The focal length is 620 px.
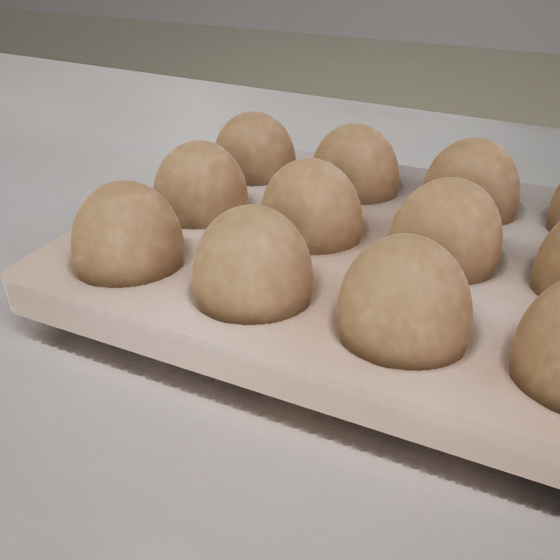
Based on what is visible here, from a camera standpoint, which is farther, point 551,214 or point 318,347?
point 551,214

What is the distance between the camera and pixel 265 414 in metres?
0.20

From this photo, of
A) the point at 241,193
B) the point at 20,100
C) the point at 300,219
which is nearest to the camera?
the point at 300,219

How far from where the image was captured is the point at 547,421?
0.514 feet

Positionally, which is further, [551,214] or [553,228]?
[551,214]

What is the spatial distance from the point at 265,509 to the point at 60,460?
0.211ft

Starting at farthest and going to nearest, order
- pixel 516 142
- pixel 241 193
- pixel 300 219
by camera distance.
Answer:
pixel 516 142
pixel 241 193
pixel 300 219

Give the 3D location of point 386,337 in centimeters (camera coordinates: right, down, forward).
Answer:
(3.0, 1.6, 17.5)

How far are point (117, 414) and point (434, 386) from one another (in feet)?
0.33

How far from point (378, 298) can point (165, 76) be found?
0.51 metres

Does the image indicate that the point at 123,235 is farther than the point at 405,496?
Yes

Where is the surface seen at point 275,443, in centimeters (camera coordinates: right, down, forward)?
(-0.1, 5.0, 19.0)

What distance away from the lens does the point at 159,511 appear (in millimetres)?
169

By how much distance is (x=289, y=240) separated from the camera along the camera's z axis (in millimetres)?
197

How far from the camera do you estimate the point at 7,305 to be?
0.846 feet

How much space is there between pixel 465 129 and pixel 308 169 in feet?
0.87

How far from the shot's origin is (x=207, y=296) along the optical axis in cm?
19.9

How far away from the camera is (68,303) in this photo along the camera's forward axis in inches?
8.23

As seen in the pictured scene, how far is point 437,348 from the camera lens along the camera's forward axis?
175 mm

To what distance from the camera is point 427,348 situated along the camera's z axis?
17.4cm

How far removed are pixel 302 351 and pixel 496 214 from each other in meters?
0.09

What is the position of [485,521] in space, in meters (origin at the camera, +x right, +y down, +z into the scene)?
(0.055, 0.064, 0.165)

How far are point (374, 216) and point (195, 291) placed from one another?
93mm
